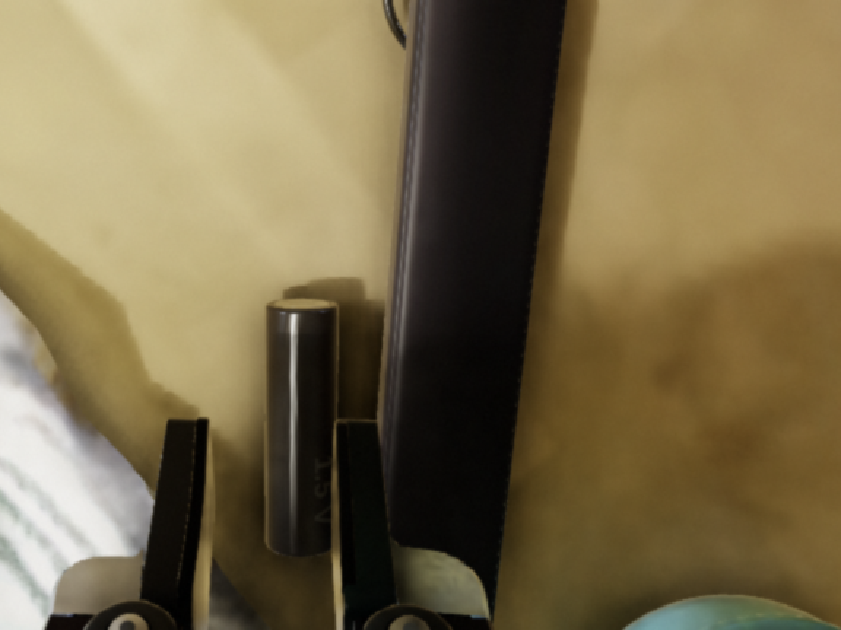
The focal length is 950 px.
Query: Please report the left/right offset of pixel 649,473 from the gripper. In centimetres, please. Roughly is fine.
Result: 8 centimetres right
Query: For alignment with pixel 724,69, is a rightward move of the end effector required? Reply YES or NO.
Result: YES
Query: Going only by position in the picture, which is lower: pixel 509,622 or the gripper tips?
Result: pixel 509,622
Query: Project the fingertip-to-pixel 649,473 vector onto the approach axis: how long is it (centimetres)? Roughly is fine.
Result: 3 centimetres
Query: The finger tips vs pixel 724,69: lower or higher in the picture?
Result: lower
